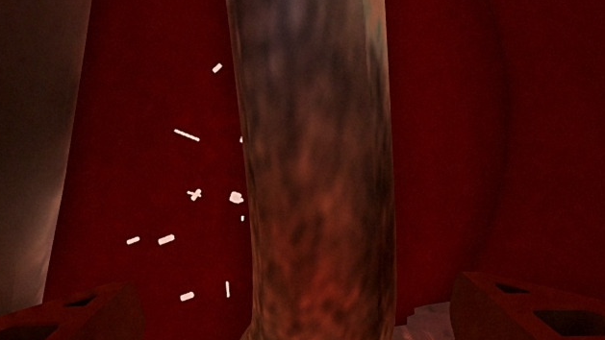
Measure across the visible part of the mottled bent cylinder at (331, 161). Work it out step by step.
Physical span ≈ 3.5 cm
Opposite edges: (244, 163), (393, 161)
Span in pixels = √((393 − 244)² + (163 − 161)²) = 149 px
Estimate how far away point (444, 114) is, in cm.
12.5
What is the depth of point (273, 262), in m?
0.098
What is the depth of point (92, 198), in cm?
12.0
